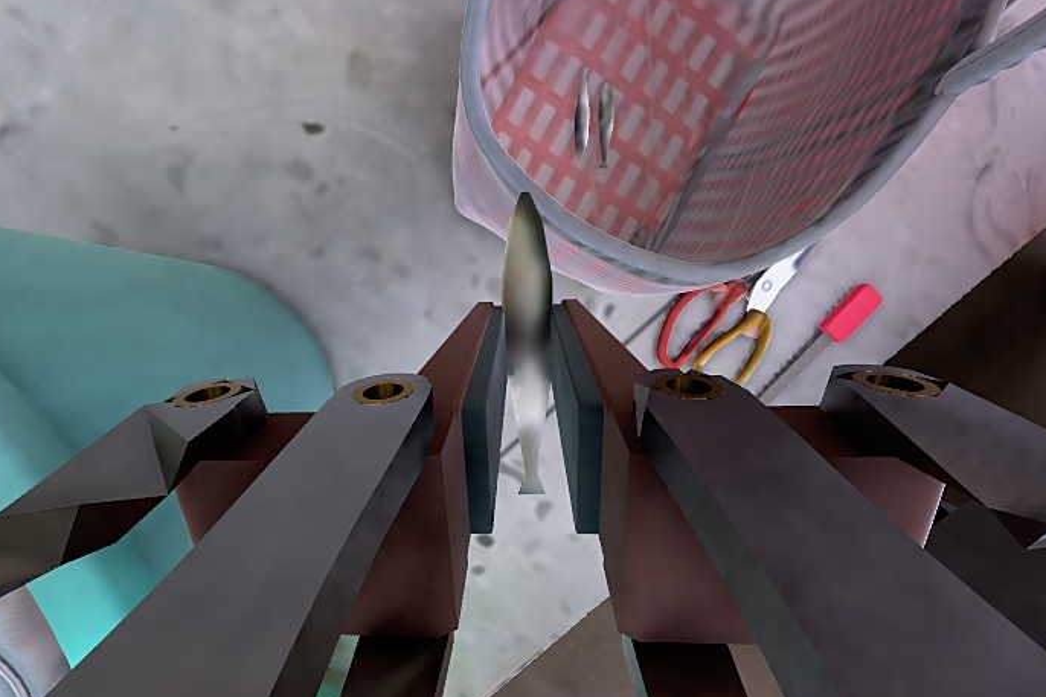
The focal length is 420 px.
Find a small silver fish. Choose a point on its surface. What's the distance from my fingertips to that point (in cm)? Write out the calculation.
Where the fingertips would meet: at (528, 343), depth ~ 10.7 cm
Small silver fish: at (528, 357), depth ~ 10.4 cm
Ahead = object depth - fingertip depth = 10.4 - 10.7 = -0.3 cm
Right of the fingertips ~ 0.0 cm
Down from the fingertips ~ 0.4 cm
Distance = sqrt(ahead**2 + right**2 + down**2) = sqrt((-0.3)**2 + 0.0**2 + 0.4**2) = 0.5 cm
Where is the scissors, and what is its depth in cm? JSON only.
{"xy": [760, 325], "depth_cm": 40.2}
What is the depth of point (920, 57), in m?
0.212
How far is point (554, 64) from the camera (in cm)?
34.4
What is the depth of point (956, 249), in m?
0.411
